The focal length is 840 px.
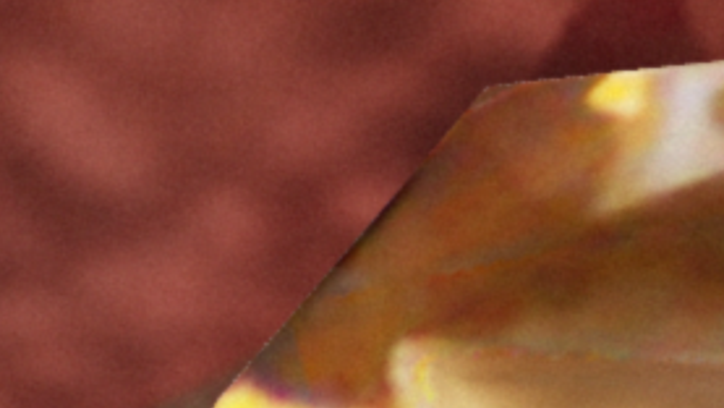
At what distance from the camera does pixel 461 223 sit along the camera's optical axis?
0.315 ft

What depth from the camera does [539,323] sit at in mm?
78

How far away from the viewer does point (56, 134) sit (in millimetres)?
118

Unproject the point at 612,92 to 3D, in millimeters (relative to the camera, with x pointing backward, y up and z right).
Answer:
(-101, 14, 31)

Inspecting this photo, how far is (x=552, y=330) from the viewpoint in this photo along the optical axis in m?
0.08

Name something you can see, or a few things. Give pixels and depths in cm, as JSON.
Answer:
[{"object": "shiny brown polygonal block", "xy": [680, 281], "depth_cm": 7.4}]

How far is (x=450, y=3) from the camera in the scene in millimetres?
115

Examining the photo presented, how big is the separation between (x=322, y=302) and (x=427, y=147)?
3.7 centimetres

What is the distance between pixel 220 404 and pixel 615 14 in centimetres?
7.5

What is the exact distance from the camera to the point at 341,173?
12.6 centimetres

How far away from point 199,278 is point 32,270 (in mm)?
22

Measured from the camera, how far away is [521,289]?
0.08 meters

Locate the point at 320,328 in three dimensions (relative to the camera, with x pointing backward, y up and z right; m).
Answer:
(-0.094, -0.014, -0.004)

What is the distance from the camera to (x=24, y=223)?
0.406ft
